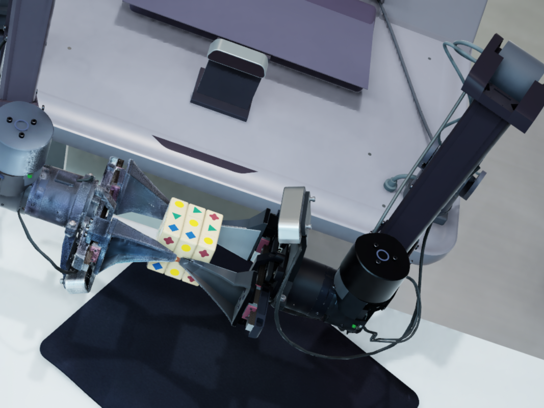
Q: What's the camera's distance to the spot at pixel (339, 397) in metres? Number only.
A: 1.40
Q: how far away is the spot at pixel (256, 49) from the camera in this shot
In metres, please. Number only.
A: 1.70
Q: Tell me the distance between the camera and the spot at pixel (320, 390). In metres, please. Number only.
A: 1.39
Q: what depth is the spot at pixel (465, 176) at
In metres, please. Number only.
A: 1.26
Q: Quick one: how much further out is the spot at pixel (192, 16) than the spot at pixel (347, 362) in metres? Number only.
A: 0.23
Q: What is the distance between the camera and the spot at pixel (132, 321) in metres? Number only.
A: 1.37
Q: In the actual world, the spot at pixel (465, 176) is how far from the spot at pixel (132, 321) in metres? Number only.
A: 0.41
